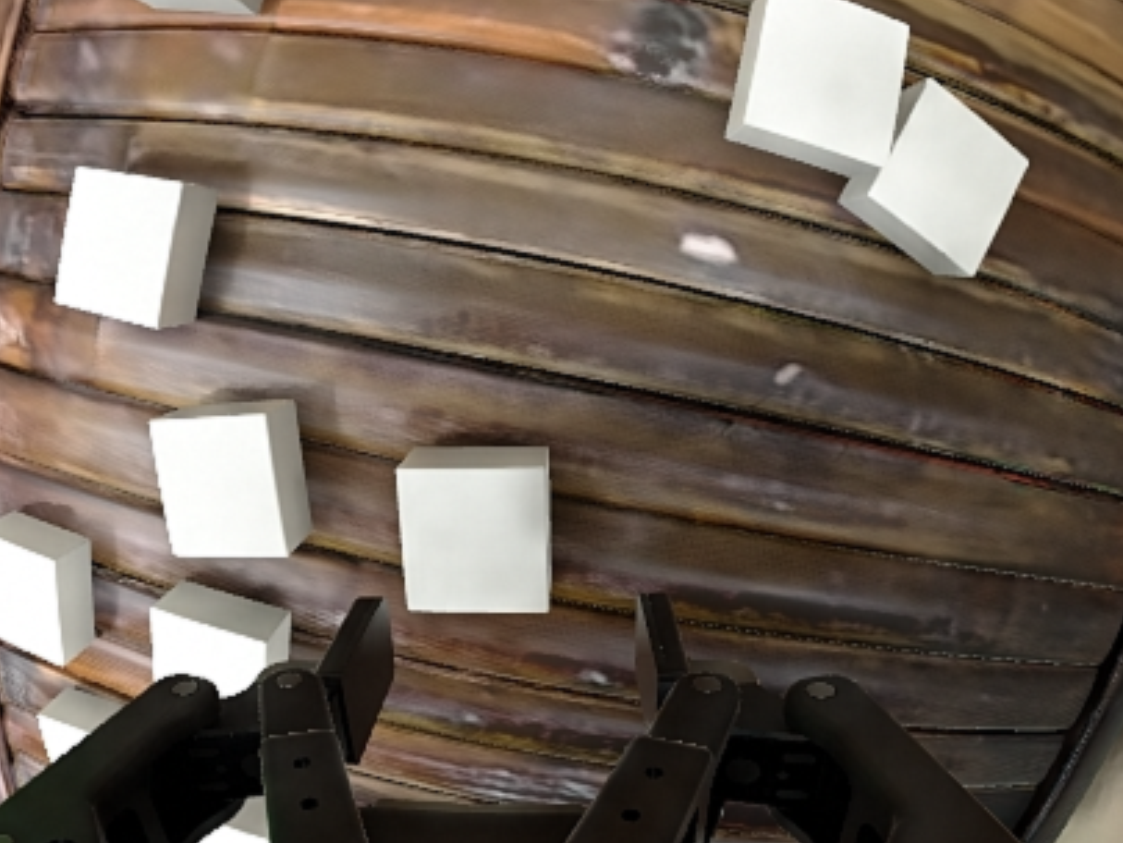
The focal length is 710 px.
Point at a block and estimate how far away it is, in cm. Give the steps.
Position in the image: (489, 558)
Edges: (474, 447), (474, 612)
Size in pixels = 612 − 447 = 165 px
True size ≈ 5.2 cm
Distance = focal length × true size ÷ size in pixels = 710 × 5.2 ÷ 165 = 22.4 cm
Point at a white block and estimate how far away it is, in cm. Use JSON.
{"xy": [919, 209], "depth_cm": 18.7}
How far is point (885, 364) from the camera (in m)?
0.223
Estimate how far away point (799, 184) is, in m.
0.212
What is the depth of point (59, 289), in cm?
19.9
